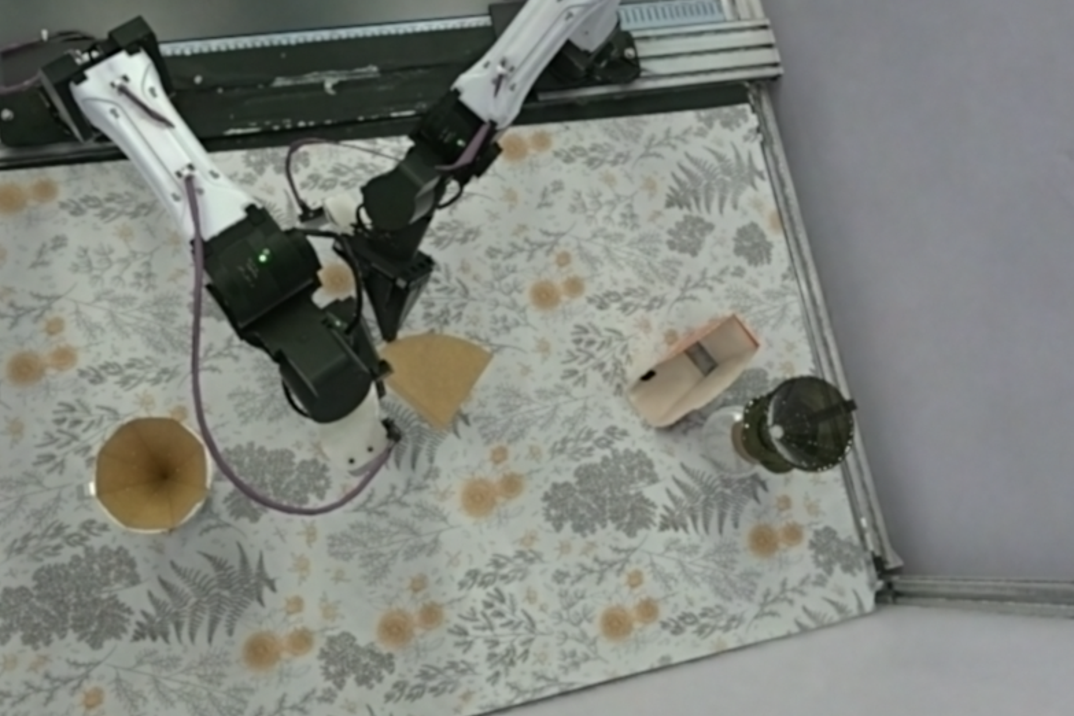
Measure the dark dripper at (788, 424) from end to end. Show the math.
Real span ≈ 12.3 cm
Endpoints: (743, 424), (854, 424)
Apparent span = 854 − 743 = 111 px
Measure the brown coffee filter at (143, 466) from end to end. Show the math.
Real span ≈ 10.4 cm
Endpoints: (111, 435), (190, 511)
Apparent span = √((190 − 111)² + (511 − 435)²) = 110 px
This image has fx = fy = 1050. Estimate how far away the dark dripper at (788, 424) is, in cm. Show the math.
Distance = focal length × real span ÷ apparent span = 1050 × 12.3 ÷ 111 = 116.4 cm
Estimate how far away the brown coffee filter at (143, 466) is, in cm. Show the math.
Distance = focal length × real span ÷ apparent span = 1050 × 10.4 ÷ 110 = 99.3 cm
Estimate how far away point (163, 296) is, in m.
1.247
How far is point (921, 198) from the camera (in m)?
1.248
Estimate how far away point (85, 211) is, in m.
1.254
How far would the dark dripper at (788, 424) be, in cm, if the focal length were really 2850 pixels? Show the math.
Distance = focal length × real span ÷ apparent span = 2850 × 12.3 ÷ 111 = 315.8 cm
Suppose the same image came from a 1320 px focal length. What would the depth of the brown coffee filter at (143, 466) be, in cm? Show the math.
Distance = focal length × real span ÷ apparent span = 1320 × 10.4 ÷ 110 = 124.8 cm
